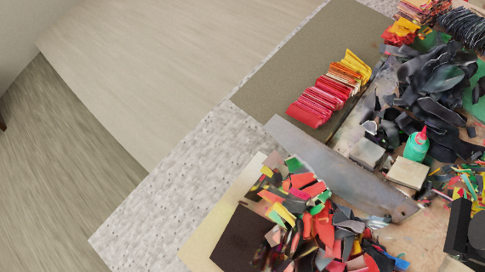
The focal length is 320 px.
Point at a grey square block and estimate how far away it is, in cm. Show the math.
Location: (369, 150)
Endpoints: (354, 147), (381, 162)
Span in the image = sqrt((381 - 354)^2 + (162 - 147)^2) = 31 px
Real span: about 7.3 cm
Distance from the camera = focal length * real span / span in the image = 320 * 7.3 / 31 = 75.4 cm
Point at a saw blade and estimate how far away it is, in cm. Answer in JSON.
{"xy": [318, 156], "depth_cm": 74.6}
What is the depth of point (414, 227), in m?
0.629
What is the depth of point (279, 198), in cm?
65.8
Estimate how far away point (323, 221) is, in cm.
63.3
